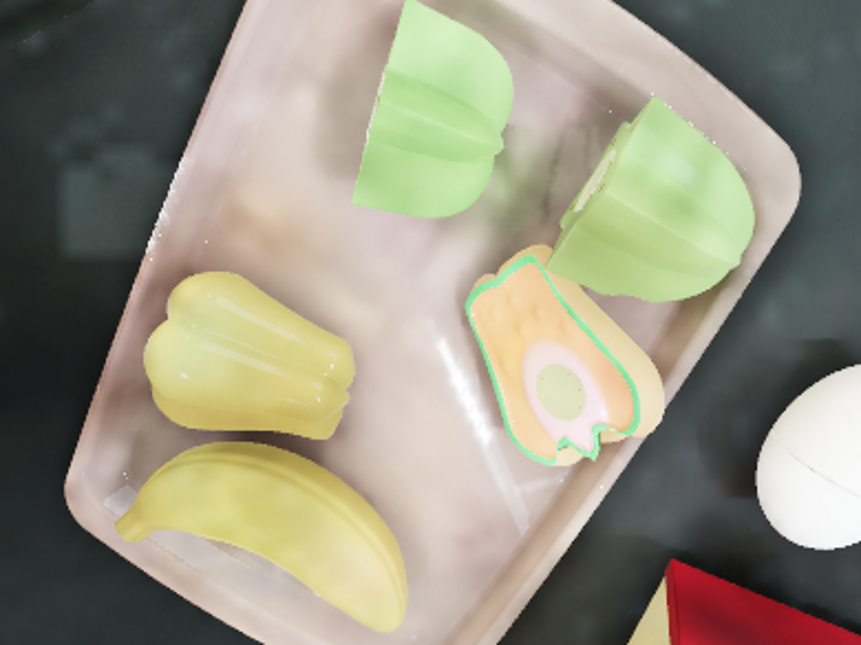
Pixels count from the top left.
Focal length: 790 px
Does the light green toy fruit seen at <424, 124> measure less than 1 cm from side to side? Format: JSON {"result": false}
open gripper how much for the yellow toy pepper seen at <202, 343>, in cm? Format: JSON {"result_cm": 5.7}
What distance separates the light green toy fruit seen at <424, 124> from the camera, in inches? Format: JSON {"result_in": 6.9}
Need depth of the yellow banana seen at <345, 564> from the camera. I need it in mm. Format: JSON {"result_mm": 233}
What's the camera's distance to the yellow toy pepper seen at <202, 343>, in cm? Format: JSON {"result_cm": 22.1}
